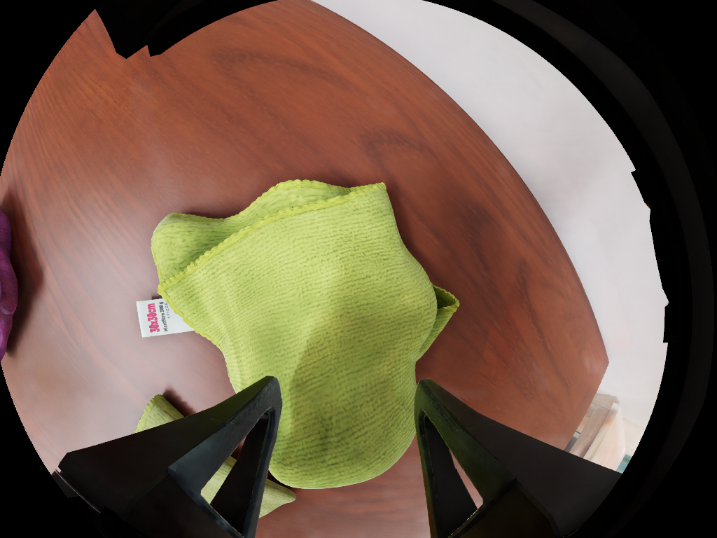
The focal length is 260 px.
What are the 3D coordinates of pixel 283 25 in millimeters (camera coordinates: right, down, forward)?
(-61, -200, 135)

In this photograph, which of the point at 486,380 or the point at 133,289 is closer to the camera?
the point at 133,289

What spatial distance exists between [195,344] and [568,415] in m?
0.482

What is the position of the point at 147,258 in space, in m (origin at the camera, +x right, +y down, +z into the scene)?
(-0.131, -0.007, 0.121)

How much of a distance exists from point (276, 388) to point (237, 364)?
3.6 cm

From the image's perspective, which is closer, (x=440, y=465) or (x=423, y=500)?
(x=440, y=465)

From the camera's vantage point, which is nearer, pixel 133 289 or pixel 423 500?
pixel 133 289

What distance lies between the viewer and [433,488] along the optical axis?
5.7cm

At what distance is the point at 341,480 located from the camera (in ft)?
0.259

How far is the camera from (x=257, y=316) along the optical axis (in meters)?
0.116

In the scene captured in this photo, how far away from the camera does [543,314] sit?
21.2cm

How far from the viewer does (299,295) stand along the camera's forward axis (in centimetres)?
12.4

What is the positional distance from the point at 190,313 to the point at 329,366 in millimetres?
80

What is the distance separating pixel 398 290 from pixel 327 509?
0.213 metres

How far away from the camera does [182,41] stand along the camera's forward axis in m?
0.112

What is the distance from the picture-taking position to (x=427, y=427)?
7.5 cm

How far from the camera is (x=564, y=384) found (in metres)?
0.239
